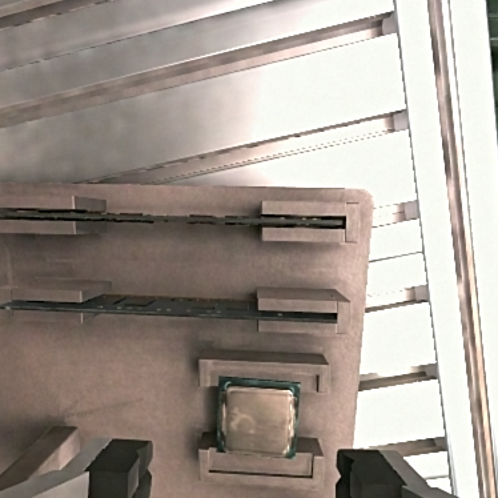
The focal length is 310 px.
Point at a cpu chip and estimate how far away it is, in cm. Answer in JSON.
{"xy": [240, 426], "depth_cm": 13.8}
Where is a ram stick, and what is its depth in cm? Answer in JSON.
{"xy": [169, 310], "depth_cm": 12.0}
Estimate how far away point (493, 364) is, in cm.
14.9
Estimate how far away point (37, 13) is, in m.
0.15
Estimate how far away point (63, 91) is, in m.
0.14
